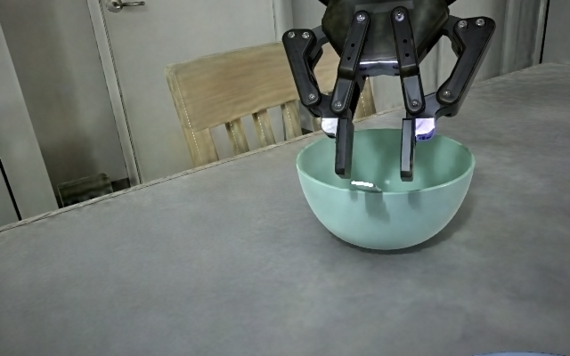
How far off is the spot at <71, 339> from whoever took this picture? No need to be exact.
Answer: 32 cm
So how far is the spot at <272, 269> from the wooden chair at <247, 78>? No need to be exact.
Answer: 40 cm
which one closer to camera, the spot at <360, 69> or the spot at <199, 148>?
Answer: the spot at <360, 69>
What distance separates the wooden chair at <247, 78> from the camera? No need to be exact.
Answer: 70 cm
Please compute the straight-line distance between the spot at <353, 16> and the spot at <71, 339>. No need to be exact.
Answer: 29 cm
